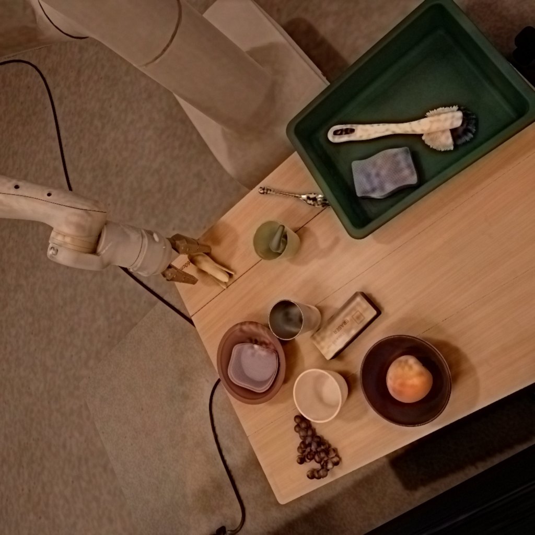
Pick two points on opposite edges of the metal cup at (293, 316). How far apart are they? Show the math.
True size ≈ 6.9 cm
Endpoints: (285, 299), (301, 334)
Size in pixels = √((301 − 285)² + (334 − 299)²) = 38 px
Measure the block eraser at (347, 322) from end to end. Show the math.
True size ≈ 13.4 cm
Endpoints: (319, 350), (370, 300)
Size in pixels = √((370 − 319)² + (350 − 300)²) = 71 px
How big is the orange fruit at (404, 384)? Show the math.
True size ≈ 7.0 cm
Endpoints: (393, 397), (422, 364)
Size in pixels = √((422 − 393)² + (397 − 364)²) = 44 px
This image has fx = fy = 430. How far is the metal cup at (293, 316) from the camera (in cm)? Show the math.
Distance from the camera = focal length × true size / size in pixels = 430 × 6.9 / 38 = 78.1 cm
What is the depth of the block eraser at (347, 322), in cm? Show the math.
Distance from the camera = focal length × true size / size in pixels = 430 × 13.4 / 71 = 81.2 cm
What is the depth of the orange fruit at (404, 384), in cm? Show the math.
Distance from the camera = focal length × true size / size in pixels = 430 × 7.0 / 44 = 68.4 cm
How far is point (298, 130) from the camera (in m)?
0.828
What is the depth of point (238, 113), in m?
1.013
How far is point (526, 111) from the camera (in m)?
0.632
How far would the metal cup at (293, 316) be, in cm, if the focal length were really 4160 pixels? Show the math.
Distance from the camera = focal length × true size / size in pixels = 4160 × 6.9 / 38 = 755.4 cm
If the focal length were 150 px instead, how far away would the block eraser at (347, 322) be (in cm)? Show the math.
Distance from the camera = focal length × true size / size in pixels = 150 × 13.4 / 71 = 28.3 cm
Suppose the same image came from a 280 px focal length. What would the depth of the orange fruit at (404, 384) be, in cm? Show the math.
Distance from the camera = focal length × true size / size in pixels = 280 × 7.0 / 44 = 44.5 cm
